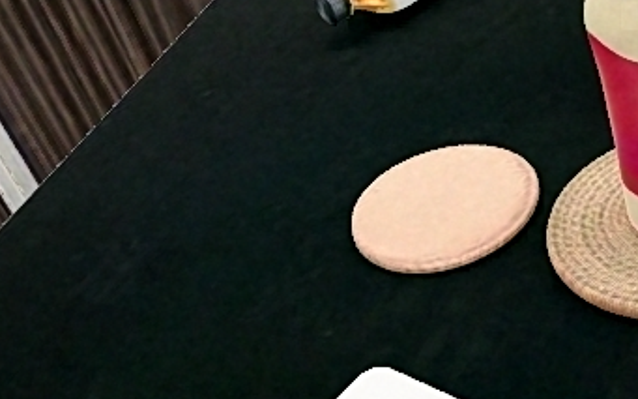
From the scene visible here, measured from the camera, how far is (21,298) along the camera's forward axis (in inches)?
33.14

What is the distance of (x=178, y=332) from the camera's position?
2.454ft

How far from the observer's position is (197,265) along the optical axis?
2.620ft

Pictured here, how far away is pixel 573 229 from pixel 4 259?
43.4 cm

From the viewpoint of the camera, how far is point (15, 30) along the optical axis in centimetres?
154.8

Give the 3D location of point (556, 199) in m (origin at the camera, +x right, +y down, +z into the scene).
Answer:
(0.144, 0.000, 0.718)

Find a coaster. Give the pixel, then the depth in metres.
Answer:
(496, 203), 0.724 metres

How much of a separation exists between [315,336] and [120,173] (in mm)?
296

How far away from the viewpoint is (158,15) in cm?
159.8

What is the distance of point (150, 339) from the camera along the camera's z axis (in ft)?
2.468

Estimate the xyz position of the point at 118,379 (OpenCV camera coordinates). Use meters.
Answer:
(-0.120, 0.108, 0.733)

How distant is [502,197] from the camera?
727mm

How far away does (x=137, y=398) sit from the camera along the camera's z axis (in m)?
0.713

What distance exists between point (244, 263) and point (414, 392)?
0.191m

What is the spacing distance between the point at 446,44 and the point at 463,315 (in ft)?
1.015
